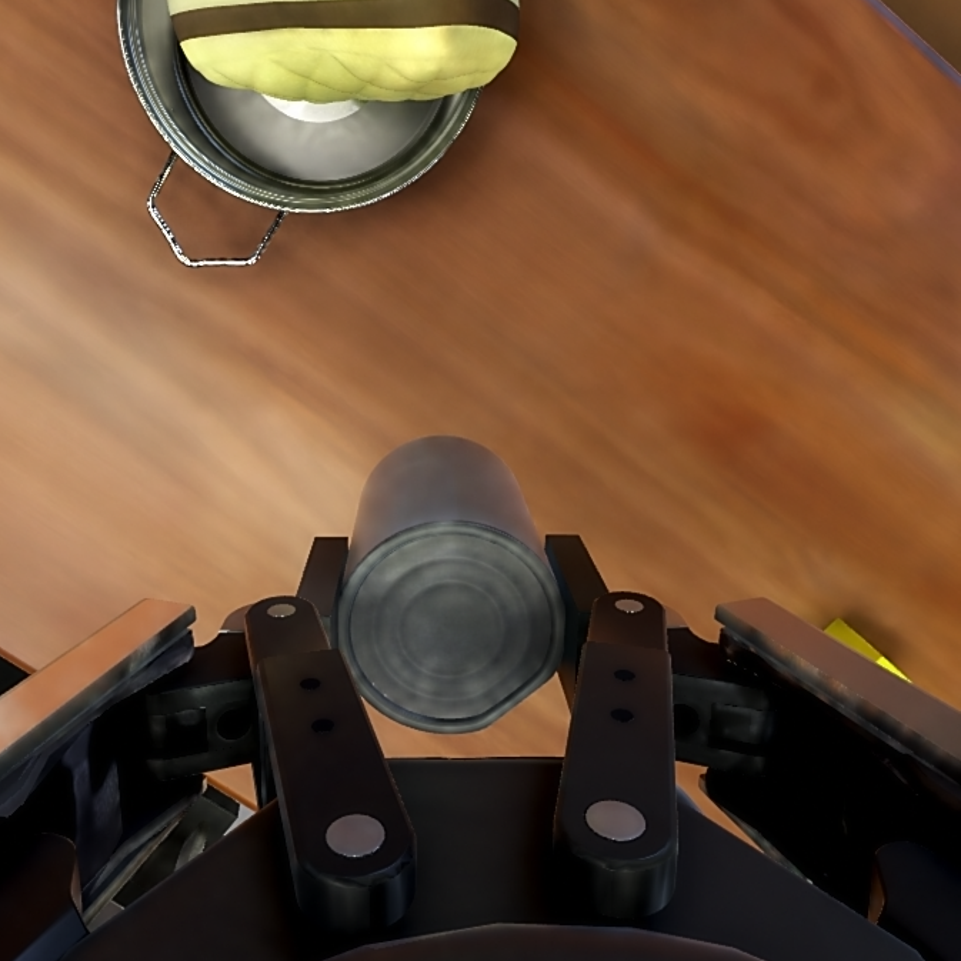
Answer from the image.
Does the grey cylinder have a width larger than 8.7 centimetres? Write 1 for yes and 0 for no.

0

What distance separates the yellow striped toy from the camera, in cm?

19 centimetres

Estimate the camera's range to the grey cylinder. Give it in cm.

16 centimetres

